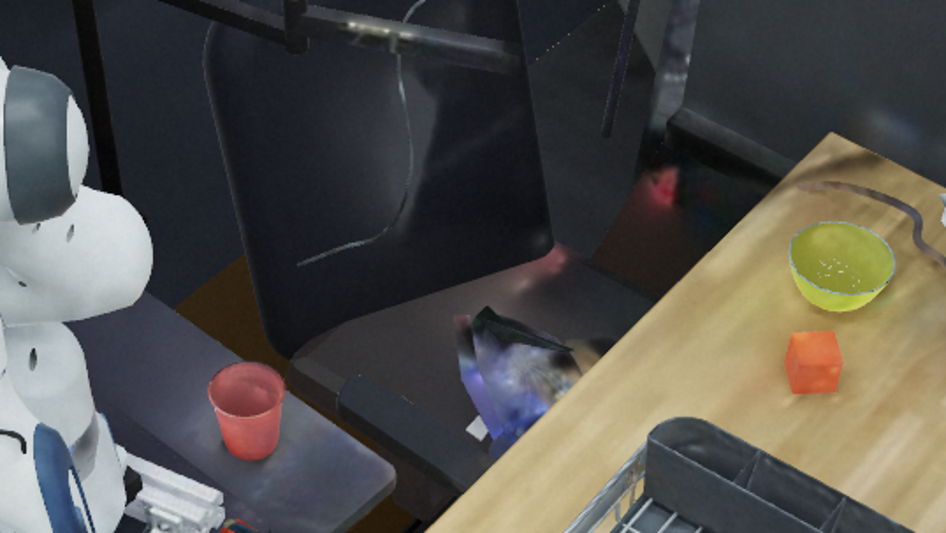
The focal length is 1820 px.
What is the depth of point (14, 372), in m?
1.582
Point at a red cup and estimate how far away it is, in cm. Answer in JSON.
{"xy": [248, 400], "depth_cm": 194.8}
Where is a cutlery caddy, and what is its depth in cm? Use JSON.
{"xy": [695, 472], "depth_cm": 179.1}
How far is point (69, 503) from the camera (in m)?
1.244
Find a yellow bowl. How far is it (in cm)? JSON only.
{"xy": [822, 250], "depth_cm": 217.7}
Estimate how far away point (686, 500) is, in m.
1.833
